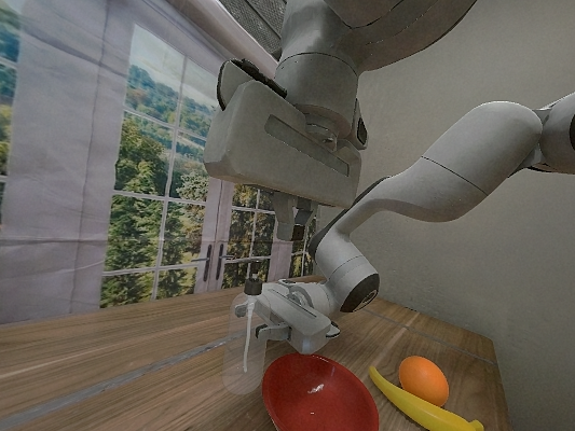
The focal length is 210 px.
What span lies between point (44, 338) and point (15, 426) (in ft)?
0.624

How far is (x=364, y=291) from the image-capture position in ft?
1.279

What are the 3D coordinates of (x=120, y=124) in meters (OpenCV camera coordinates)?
(-0.394, -0.214, 0.486)

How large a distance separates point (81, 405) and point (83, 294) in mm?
296

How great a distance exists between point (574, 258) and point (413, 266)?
1.415 feet

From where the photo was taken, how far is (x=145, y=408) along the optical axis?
285mm

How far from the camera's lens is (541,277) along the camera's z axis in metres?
0.658

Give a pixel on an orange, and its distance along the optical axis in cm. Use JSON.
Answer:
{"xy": [419, 384], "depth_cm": 35.6}

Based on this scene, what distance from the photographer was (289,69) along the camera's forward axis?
185 millimetres

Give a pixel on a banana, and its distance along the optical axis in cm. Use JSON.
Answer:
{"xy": [400, 398], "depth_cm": 34.8}

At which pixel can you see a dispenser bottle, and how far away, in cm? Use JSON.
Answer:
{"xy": [250, 311], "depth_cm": 32.2}

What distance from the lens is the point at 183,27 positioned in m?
0.565

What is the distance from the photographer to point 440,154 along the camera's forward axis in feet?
0.991

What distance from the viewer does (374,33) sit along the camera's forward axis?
0.158m

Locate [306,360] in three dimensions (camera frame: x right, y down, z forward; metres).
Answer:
(0.035, 0.262, 0.370)

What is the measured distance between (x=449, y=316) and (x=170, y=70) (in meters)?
1.242

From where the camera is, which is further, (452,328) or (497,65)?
(497,65)

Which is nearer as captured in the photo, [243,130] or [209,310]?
[243,130]

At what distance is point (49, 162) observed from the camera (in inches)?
16.28

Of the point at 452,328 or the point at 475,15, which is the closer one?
the point at 452,328
